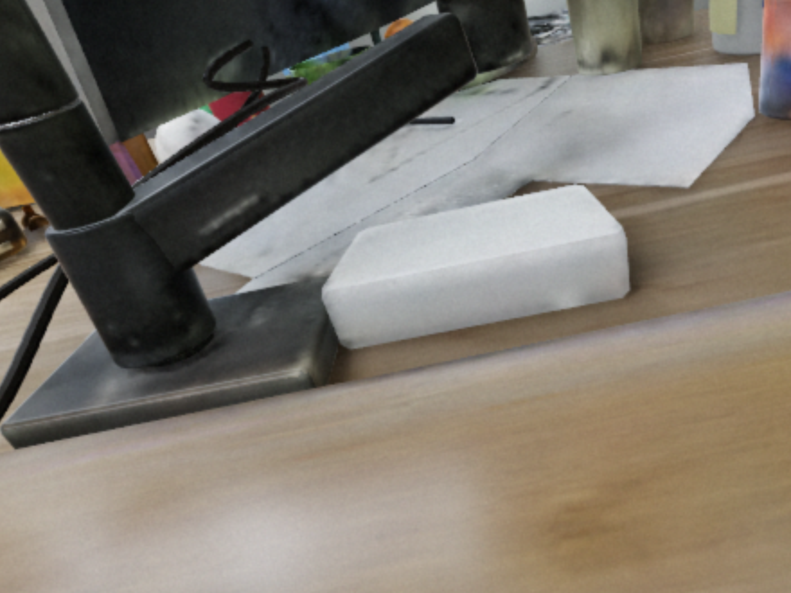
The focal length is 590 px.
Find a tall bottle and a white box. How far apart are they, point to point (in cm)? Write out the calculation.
Tall bottle: pixel (613, 31), depth ≈ 59.8 cm
White box: pixel (477, 250), depth ≈ 28.9 cm
Difference across the image ≈ 29.8 cm
Depth difference = 59.8 - 28.9 = 30.9 cm
Straight-line distance = sqrt(difference across the image^2 + depth difference^2) = sqrt(29.8^2 + 30.9^2) = 42.9 cm
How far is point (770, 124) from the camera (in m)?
0.437
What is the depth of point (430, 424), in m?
0.191
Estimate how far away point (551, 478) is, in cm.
16.4
